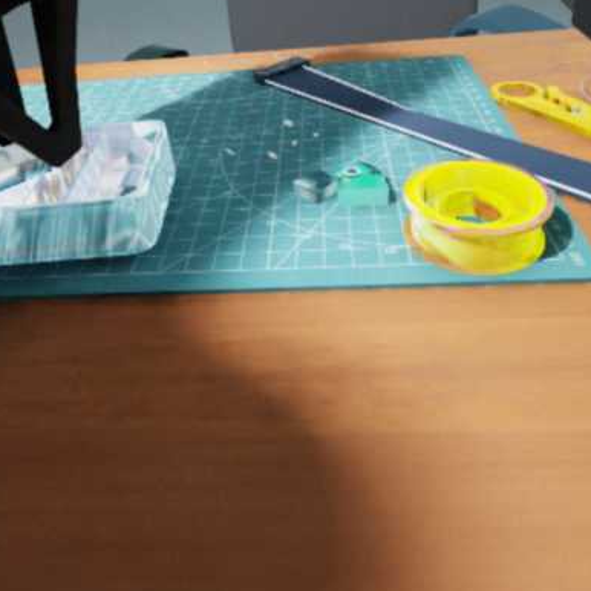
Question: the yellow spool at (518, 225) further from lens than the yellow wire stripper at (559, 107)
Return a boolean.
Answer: false

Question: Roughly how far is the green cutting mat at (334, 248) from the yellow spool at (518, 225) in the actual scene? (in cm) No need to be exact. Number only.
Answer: 6

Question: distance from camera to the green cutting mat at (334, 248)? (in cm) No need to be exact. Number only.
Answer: 20

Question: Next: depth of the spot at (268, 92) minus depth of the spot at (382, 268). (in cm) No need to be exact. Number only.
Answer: 13

